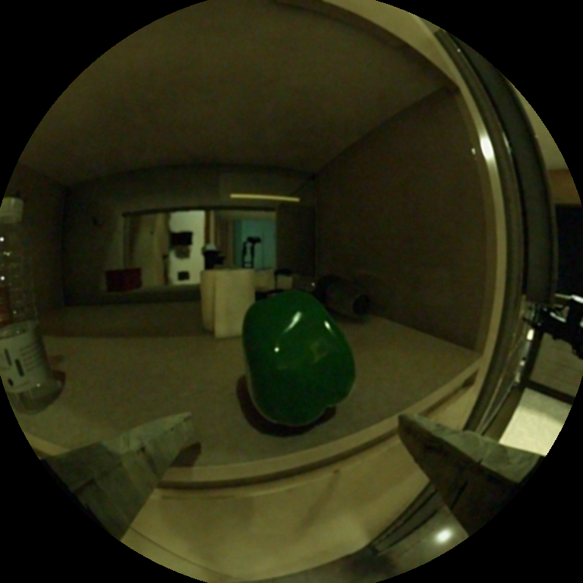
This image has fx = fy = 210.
What's the sideways correction so the jaws line up with the spot at x=259, y=430, in m?
=> 0.02 metres left.
what sideways move puts the gripper in line with the spot at x=398, y=396, in m?
=> 0.09 metres right.
Does the hand's line of travel pass the green bell pepper near x=285, y=352 at a distance of 0.014 metres or less? Return a boolean.
=> False
The green bell pepper near x=285, y=352: still ahead of the fingertips after they advance 0.07 metres in the direction they face? Return a boolean.
=> False
lateral delta fingertips to the paper roll near x=234, y=297
I need it in m.
=> 0.09 metres left.
